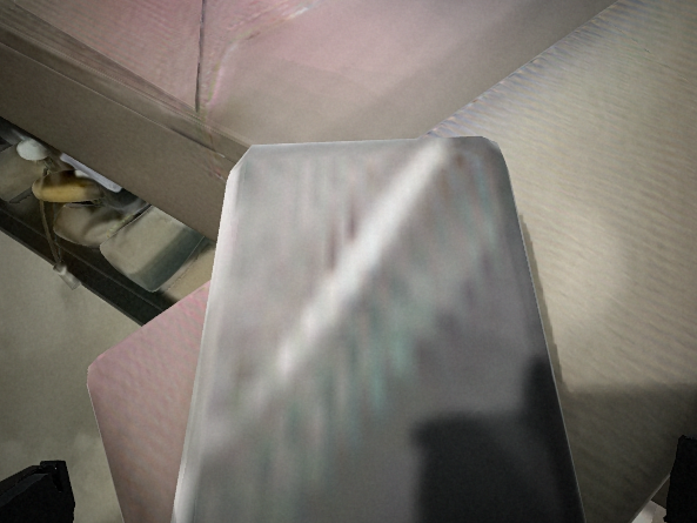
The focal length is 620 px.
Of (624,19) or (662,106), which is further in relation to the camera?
(624,19)

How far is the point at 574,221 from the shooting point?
19.7 centimetres

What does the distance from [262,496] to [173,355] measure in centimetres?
8.2

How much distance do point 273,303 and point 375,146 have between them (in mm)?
52

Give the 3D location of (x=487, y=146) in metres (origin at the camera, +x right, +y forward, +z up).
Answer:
(0.034, 0.153, 0.028)

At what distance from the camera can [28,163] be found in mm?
1049

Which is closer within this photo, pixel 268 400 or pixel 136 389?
pixel 268 400

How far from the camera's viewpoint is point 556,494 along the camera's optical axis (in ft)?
0.33

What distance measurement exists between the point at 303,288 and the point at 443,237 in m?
0.03

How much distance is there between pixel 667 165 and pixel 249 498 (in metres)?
0.18

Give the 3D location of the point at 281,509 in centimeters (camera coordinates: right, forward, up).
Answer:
(-1.1, 10.1, -4.1)

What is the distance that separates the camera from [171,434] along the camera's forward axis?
0.16 metres

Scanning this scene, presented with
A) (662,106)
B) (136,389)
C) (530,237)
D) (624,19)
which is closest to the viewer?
(136,389)

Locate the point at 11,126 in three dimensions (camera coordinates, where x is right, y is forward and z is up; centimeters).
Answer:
(-57.0, 104.2, 22.8)

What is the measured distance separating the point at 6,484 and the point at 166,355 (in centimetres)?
9.1

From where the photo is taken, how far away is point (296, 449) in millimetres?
107

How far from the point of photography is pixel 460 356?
0.12 metres

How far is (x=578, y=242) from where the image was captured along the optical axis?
0.19 meters

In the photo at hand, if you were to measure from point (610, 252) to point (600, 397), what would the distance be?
0.05m

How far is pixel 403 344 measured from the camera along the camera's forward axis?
4.68 inches

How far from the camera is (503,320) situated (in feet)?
0.40

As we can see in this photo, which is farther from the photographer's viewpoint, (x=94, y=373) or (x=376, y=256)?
(x=94, y=373)

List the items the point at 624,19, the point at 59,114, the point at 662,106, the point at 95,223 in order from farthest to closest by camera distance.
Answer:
the point at 95,223 → the point at 59,114 → the point at 624,19 → the point at 662,106
